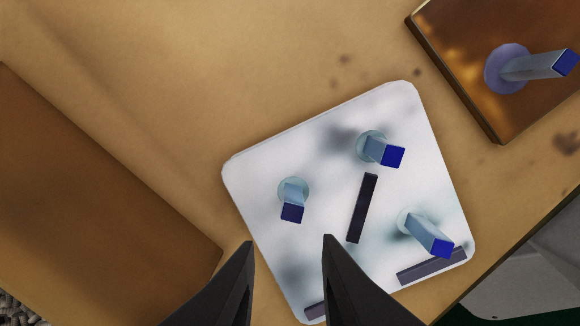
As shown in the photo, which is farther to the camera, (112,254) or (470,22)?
(470,22)

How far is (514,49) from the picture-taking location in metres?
0.20

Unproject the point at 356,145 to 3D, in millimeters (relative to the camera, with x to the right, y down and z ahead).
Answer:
(45, -12, 208)

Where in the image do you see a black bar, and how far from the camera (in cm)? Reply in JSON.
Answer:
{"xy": [361, 214], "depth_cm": 21.3}

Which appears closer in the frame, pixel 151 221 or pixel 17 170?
pixel 17 170

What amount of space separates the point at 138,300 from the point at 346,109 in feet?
0.55

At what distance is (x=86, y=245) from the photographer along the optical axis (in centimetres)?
16.7

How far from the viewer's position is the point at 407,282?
0.735 feet

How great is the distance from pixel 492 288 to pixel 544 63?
2.215 feet

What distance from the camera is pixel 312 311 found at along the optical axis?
0.23 metres

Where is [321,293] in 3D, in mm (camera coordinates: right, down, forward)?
(24, 99, 231)

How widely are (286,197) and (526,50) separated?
18.4 centimetres

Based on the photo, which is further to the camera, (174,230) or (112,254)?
(174,230)

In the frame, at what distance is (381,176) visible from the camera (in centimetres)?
21.3

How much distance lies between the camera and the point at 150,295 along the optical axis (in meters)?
0.17

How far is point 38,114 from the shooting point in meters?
0.20

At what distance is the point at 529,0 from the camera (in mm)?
195

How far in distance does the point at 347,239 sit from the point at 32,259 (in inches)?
7.02
